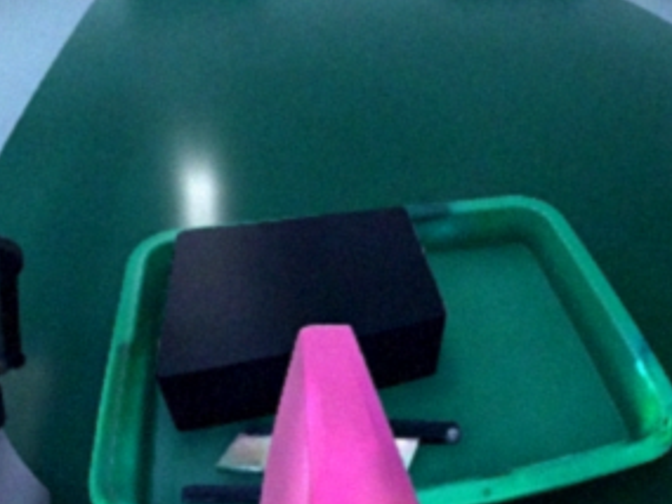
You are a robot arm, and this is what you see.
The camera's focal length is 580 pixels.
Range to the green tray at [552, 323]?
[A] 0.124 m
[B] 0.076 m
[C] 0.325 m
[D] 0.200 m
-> [C] 0.325 m
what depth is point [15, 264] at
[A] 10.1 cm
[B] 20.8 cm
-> [B] 20.8 cm
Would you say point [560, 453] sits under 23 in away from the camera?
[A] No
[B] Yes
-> [B] Yes
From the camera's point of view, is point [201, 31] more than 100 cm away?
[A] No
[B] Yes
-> [A] No
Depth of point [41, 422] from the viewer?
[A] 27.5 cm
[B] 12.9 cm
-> [A] 27.5 cm
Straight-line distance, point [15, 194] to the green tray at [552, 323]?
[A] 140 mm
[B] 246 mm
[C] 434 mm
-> [C] 434 mm
